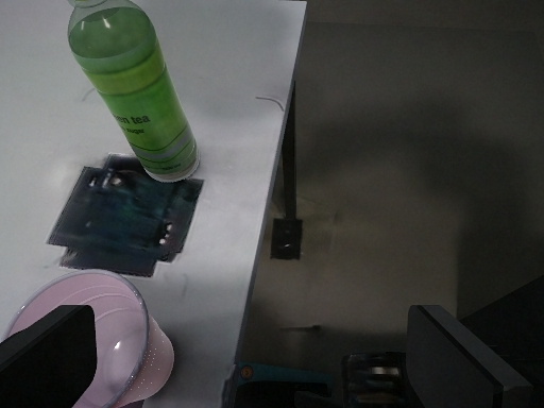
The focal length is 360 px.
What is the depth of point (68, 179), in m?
0.420
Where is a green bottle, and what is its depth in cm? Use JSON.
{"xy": [99, 27], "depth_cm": 25.1}
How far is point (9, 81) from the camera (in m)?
0.514
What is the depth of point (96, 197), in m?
0.405
